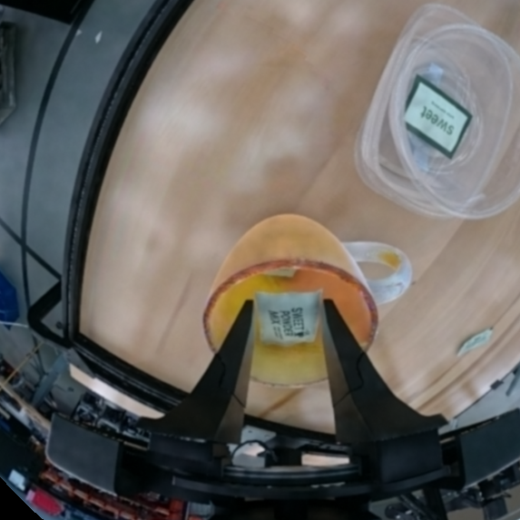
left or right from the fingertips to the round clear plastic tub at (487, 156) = right
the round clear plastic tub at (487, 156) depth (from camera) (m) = 0.132
